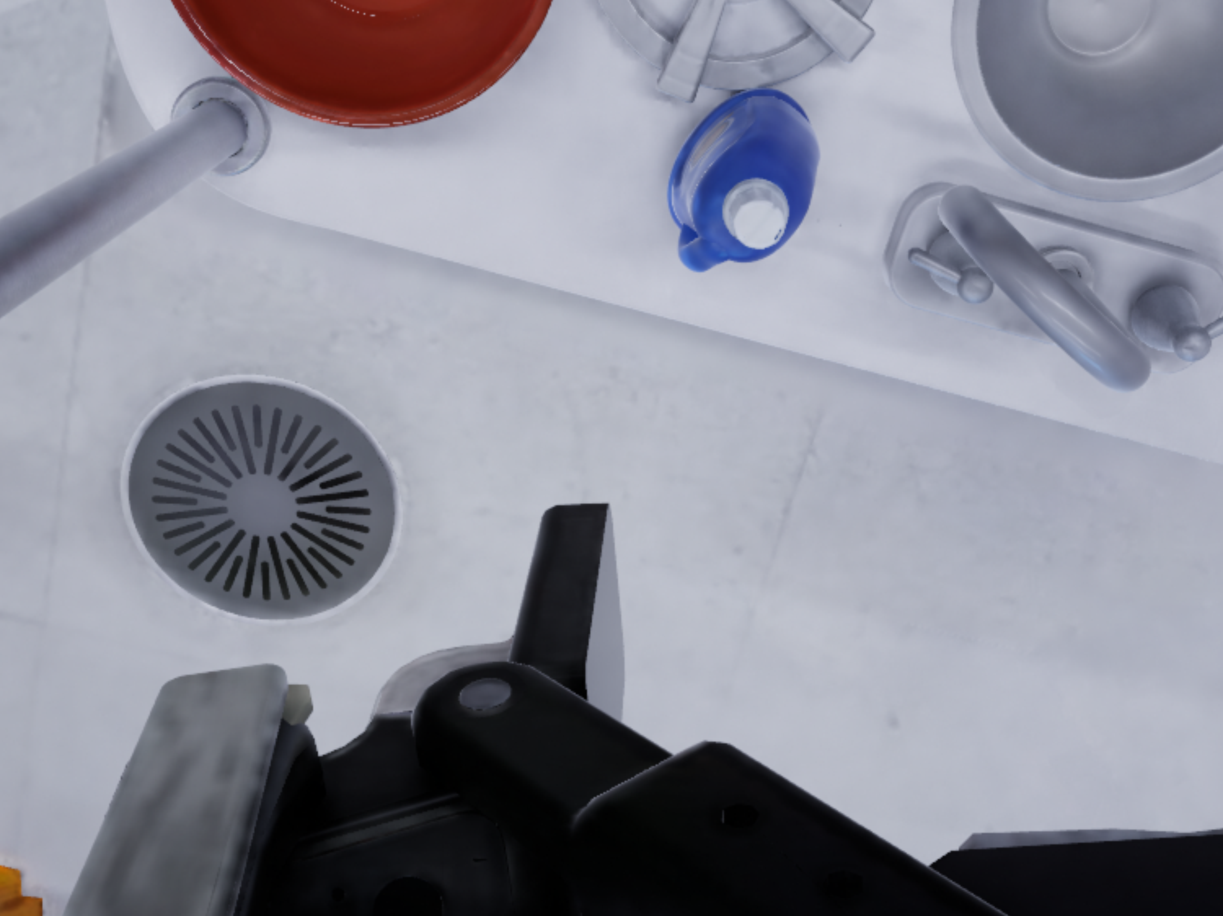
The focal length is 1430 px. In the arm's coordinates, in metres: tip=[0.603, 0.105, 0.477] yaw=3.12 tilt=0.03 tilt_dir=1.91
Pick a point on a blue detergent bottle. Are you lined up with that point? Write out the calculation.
Blue detergent bottle: at (731, 134)
Spot straight below the gripper: (753, 3)
Gap right in the picture ≈ -0.014 m
Gap up in the picture ≈ -0.043 m
Picture right, in the arm's axes = (cos(yaw), sin(yaw)) = (cos(3.12), sin(3.12)) = (-1.000, 0.022)
Picture up, in the arm's axes = (-sin(yaw), cos(yaw)) = (-0.022, -1.000)
Move = gap right × picture right + gap up × picture up = -0.014 × (-1.000, 0.022) + (-0.043) × (-0.022, -1.000) = (0.015, 0.043) m
Target = tip + move = (0.603, 0.105) + (0.015, 0.043) = (0.618, 0.148) m
Length of the move = √(0.015² + 0.043²) = 0.046 m
Lined up (within 0.02 m)? 0.046 ≥ 0.02, so no
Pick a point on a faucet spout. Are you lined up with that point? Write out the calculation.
Faucet spout: at (1104, 333)
Spot straight below the gripper: (753, 3)
Gap right in the picture ≈ 0.113 m
Gap up in the picture ≈ -0.106 m
Picture right, in the arm's axes = (cos(yaw), sin(yaw)) = (cos(3.12), sin(3.12)) = (-1.000, 0.022)
Picture up, in the arm's axes = (-sin(yaw), cos(yaw)) = (-0.022, -1.000)
Move = gap right × picture right + gap up × picture up = 0.113 × (-1.000, 0.022) + (-0.106) × (-0.022, -1.000) = (-0.111, 0.108) m
Target = tip + move = (0.603, 0.105) + (-0.111, 0.108) = (0.492, 0.213) m
Length of the move = √((-0.111)² + 0.108²) = 0.155 m
Lined up (within 0.02 m)? 0.155 ≥ 0.02, so no
